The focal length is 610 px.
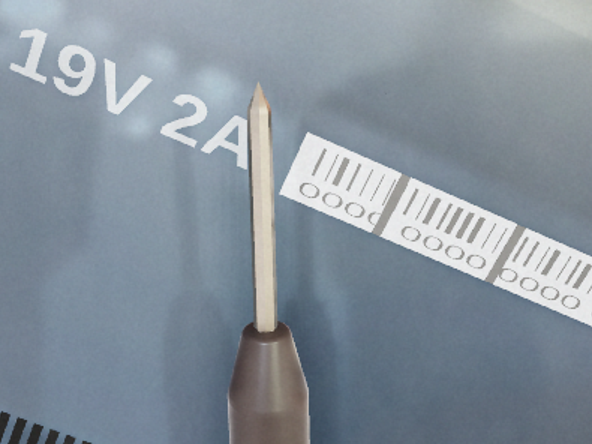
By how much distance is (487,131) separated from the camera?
0.267 ft

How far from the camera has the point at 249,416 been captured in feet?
0.215

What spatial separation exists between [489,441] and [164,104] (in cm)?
7.0

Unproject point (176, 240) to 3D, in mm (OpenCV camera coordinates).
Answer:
(-17, 3, 84)

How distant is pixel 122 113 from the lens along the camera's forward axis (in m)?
0.078

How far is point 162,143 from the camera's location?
0.080 meters

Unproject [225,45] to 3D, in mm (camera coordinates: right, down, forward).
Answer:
(-9, -22, 76)

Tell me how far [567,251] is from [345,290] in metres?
0.031

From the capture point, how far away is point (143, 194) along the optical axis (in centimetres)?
8.2

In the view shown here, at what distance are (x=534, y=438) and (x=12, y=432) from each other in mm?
80

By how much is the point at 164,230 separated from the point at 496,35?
50 mm

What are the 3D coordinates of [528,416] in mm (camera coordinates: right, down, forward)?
(35, 29, 95)

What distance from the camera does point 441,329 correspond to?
0.090 metres

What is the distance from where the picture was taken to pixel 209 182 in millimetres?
82

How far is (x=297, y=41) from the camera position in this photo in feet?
0.252

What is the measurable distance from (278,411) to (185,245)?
0.029m

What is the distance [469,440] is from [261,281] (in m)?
0.052

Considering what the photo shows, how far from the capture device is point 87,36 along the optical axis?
7.5cm
